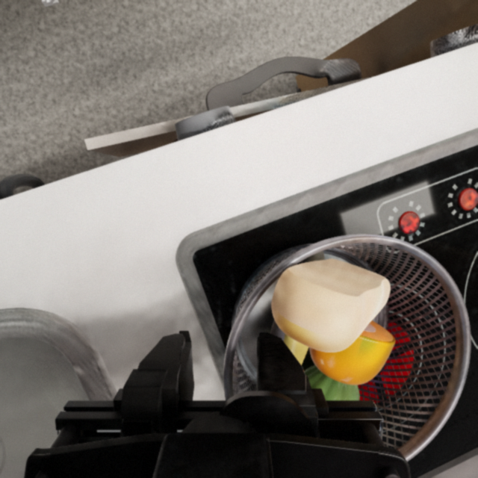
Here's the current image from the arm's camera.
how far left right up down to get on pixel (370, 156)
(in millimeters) right 73, up 85
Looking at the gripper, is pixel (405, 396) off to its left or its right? right
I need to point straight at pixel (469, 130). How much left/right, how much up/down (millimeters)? right 130, up 99
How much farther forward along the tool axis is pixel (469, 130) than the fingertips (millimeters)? 67
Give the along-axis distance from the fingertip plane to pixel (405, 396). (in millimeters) 21
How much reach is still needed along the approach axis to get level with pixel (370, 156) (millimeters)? 55
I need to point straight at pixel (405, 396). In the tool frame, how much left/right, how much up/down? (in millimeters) right 86, down 30
